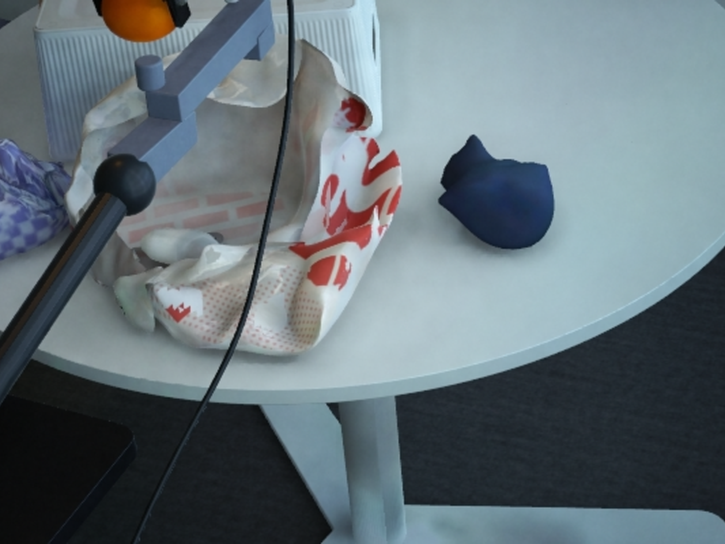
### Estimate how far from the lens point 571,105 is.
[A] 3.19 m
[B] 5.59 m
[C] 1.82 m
C

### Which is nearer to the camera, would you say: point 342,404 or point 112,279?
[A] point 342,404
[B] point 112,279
B

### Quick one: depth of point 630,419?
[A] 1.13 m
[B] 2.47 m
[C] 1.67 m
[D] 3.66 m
B

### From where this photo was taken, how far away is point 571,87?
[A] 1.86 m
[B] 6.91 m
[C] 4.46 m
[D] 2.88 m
A

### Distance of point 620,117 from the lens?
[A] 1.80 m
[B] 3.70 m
A

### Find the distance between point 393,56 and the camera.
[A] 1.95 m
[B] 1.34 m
A

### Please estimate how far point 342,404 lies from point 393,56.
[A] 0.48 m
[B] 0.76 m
A

